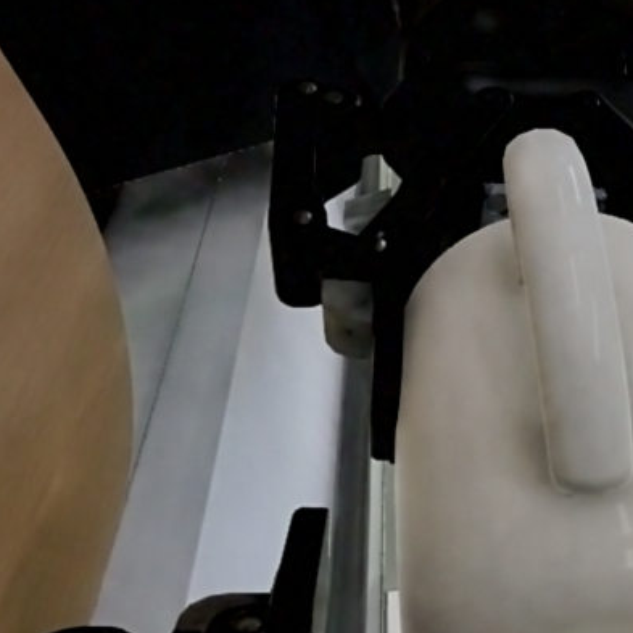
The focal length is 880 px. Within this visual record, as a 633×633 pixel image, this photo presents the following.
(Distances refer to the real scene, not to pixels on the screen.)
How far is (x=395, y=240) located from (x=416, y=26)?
7.9 centimetres

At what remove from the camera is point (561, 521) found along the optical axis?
122 millimetres

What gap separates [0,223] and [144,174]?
0.656 metres

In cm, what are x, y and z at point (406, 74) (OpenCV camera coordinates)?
(2.5, -6.7, 24.6)

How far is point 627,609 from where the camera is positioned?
116 millimetres

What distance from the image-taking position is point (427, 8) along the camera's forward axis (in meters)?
0.244

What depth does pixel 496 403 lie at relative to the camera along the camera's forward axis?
0.144 meters

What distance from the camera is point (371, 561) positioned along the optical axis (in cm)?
108.8

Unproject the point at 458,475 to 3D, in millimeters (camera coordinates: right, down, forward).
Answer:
(23, 26, 140)

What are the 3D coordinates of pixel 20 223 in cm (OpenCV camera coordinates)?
(-17.9, -5.7, 55.3)

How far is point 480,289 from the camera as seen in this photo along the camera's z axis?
0.559 ft

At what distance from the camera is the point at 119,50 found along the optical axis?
1053mm

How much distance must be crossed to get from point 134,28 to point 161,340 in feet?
1.186

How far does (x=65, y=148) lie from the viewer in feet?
3.785

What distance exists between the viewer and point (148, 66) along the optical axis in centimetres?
106.6

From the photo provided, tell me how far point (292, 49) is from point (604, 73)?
2.763 ft
